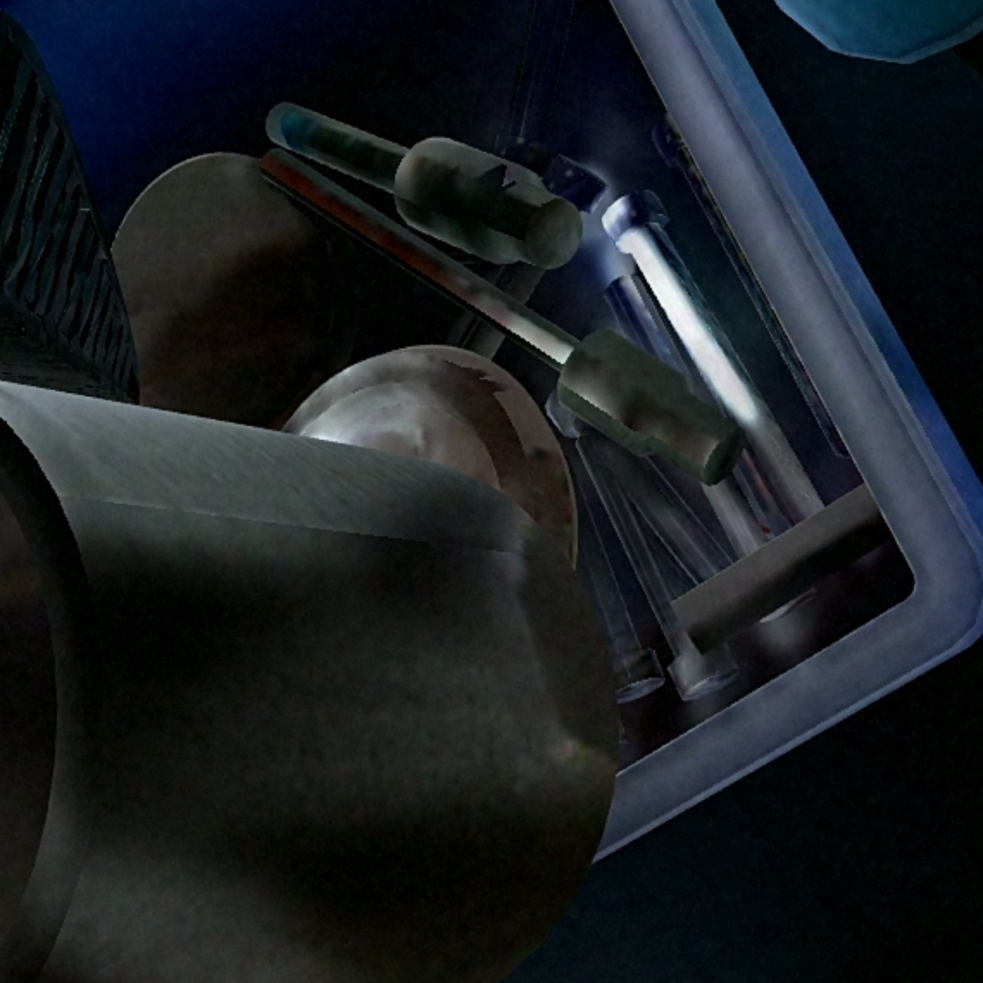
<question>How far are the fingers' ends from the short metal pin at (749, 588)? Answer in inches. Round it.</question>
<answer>The distance separating the short metal pin at (749, 588) from the fingertips is 4 inches.</answer>
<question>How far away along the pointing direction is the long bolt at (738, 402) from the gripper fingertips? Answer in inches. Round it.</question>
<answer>Counting only the direction the gripper points, the long bolt at (738, 402) is ahead of the jaw tips by 4 inches.</answer>
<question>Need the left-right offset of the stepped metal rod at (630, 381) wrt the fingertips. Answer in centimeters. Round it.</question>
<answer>Lining my fingers up with the stepped metal rod at (630, 381) takes a sideways move of 5 centimeters right.</answer>
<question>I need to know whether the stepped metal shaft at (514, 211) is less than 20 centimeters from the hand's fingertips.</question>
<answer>Yes.</answer>
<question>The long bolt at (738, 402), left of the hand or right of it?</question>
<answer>To bring the tool in line with the long bolt at (738, 402), nudge it right.</answer>
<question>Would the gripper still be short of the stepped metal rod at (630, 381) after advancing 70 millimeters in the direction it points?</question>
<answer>Yes.</answer>
